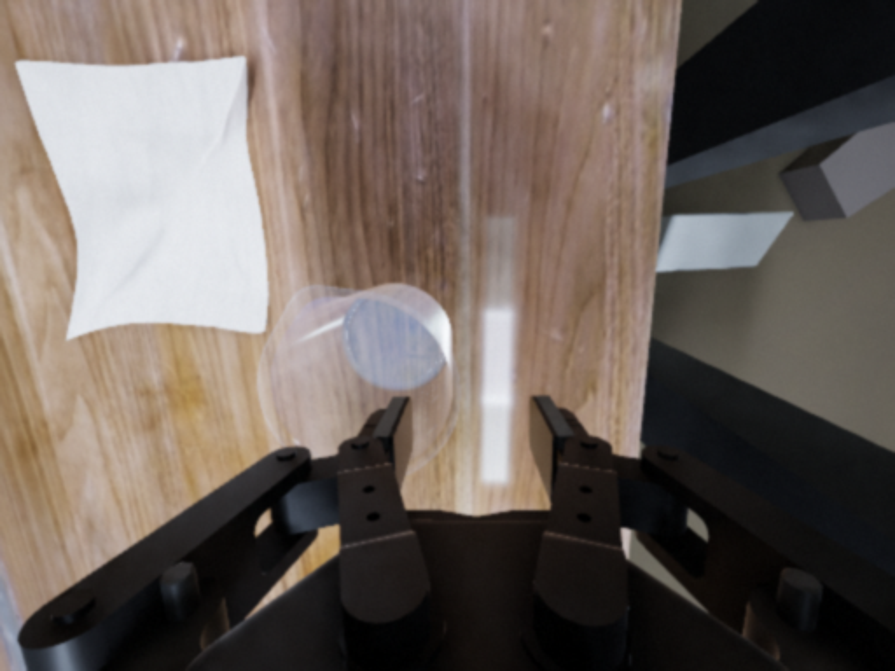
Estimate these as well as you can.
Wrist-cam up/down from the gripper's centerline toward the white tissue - up
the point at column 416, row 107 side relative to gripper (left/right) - left
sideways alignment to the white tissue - 18 cm left
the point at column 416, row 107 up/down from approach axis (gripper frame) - 14 cm up
